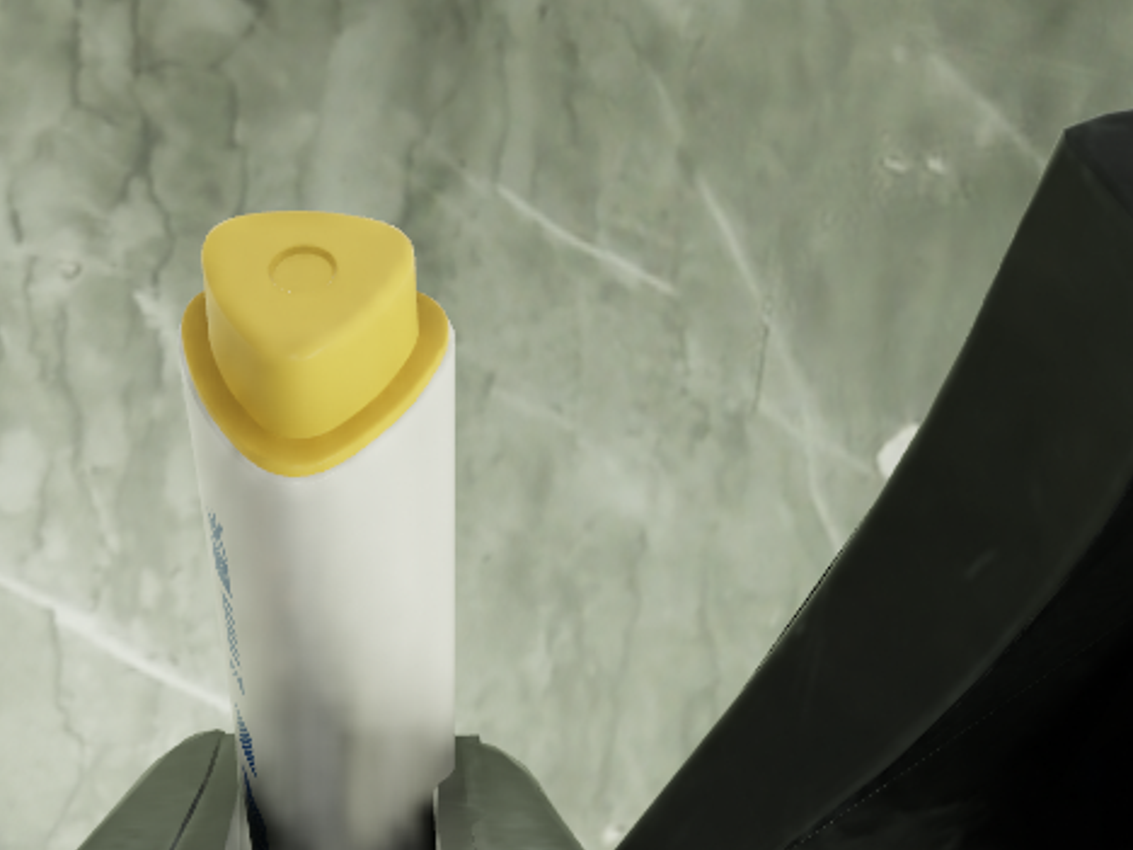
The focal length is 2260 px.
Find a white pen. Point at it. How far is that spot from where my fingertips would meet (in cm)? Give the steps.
Where the fingertips would meet: pixel (343, 727), depth: about 14.1 cm
White pen: pixel (330, 538), depth: about 10.8 cm
Ahead = object depth - fingertip depth = 10.8 - 14.1 = -3.3 cm
Right of the fingertips: about -0.1 cm
Down from the fingertips: about -1.4 cm
Straight-line distance = sqrt(ahead^2 + right^2 + down^2) = sqrt((-3.3)^2 + (-0.1)^2 + (-1.4)^2) = 3.6 cm
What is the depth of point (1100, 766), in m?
0.179
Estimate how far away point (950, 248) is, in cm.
32.8
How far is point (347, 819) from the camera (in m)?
0.126
